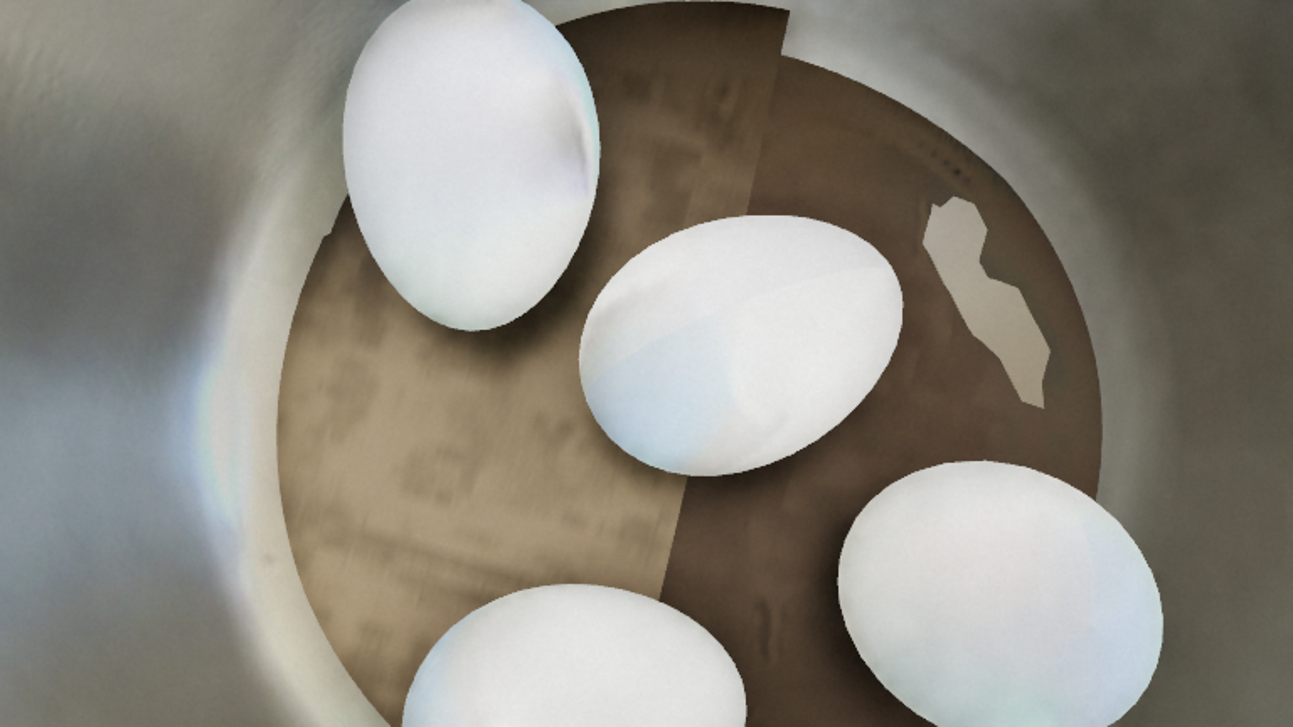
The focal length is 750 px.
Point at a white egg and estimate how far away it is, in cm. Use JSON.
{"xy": [773, 332], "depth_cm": 11.5}
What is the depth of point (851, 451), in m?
0.161
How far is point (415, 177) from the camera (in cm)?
11.6
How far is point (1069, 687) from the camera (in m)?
0.099
